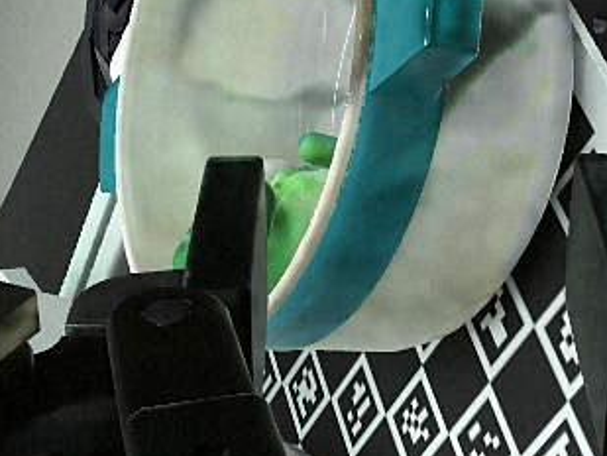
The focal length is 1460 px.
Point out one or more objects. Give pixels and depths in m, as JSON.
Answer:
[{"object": "white pot", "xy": [407, 30], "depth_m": 0.270}]

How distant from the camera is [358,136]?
281 mm

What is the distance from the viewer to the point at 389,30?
275mm

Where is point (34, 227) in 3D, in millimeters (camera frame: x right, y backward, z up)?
(-152, -837, 1)

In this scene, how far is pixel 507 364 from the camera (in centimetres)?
32.7

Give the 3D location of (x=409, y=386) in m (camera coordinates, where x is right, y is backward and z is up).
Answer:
(0.026, -0.362, -0.039)

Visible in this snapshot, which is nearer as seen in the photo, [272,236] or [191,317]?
[191,317]

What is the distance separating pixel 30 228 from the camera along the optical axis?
2.768ft

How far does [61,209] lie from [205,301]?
0.66 meters

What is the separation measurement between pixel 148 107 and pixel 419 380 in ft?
0.34

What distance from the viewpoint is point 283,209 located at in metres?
0.34

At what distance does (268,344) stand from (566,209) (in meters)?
0.07

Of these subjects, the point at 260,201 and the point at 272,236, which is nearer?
the point at 260,201

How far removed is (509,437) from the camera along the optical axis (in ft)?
1.06

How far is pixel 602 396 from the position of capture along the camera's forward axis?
16.0cm

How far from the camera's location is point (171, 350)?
13.6 centimetres

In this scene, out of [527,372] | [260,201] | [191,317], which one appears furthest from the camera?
[527,372]

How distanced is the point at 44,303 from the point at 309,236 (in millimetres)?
272
